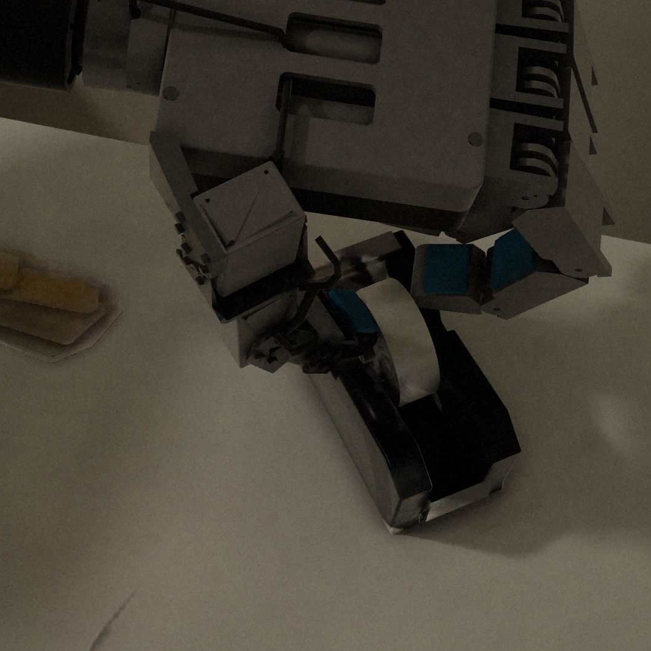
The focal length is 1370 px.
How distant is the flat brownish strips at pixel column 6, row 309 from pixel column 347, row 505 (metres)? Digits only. 0.20
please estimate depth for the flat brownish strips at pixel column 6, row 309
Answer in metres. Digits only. 0.68
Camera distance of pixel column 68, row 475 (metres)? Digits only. 0.63
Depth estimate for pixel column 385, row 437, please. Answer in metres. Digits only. 0.56
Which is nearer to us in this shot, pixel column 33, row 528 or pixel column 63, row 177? pixel column 33, row 528
